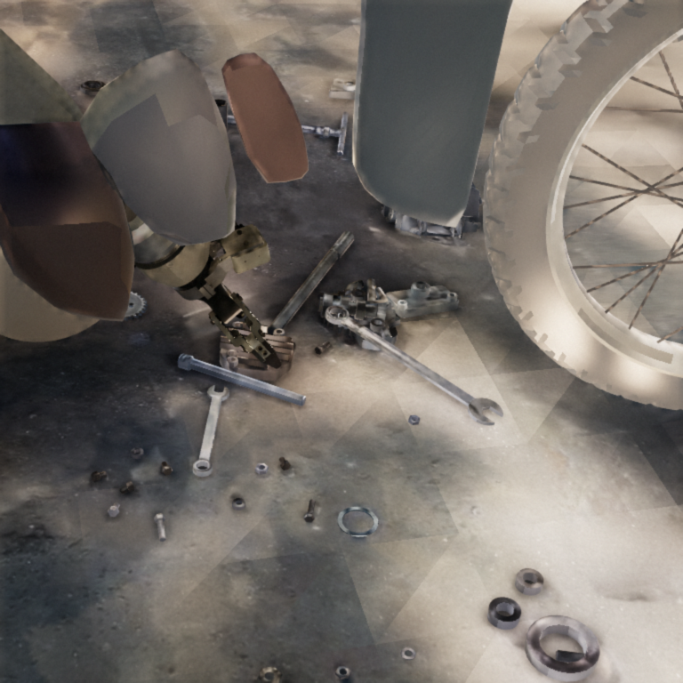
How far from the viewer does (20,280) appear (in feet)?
3.093

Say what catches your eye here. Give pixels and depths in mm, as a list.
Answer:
- bushing (502, 623): 1086 mm
- large silver spanner (360, 330): 1408 mm
- long dark bar (300, 300): 1477 mm
- silver extension bar (263, 388): 1336 mm

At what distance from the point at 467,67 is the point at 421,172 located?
0.371ft

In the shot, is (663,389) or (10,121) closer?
(10,121)

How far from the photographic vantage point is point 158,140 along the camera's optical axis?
2.767ft

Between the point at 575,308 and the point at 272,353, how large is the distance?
34.4cm

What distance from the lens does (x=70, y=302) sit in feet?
2.993

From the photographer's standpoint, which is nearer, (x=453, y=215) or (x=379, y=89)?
(x=379, y=89)

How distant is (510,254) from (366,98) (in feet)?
0.634

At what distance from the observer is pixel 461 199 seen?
1.158 m

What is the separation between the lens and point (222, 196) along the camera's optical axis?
879mm

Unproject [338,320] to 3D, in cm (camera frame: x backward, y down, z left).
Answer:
(-141.4, -2.4, 0.4)

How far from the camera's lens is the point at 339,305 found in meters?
1.444

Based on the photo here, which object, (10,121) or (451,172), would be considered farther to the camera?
(451,172)

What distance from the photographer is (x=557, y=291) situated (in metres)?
1.148

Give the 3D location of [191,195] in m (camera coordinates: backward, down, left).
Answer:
(-0.866, -0.105, 0.107)

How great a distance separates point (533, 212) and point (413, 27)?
0.634ft

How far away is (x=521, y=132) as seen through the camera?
40.50 inches
